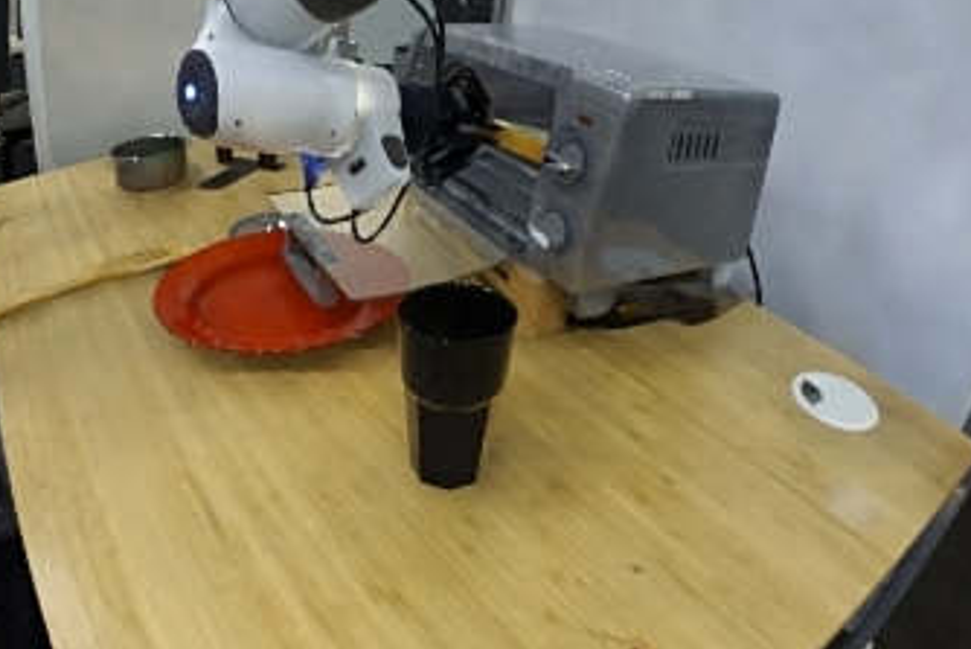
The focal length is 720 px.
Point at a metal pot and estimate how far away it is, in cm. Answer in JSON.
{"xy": [140, 167], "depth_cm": 90.3}
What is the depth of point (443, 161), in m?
0.703
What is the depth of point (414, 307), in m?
0.464
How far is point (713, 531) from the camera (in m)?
0.479
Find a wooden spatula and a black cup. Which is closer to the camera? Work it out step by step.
Wooden spatula: at (120, 266), depth ≈ 72.1 cm
Black cup: at (452, 432), depth ≈ 45.9 cm
Comparison: 45.9 < 72.1
Closer to the camera: black cup
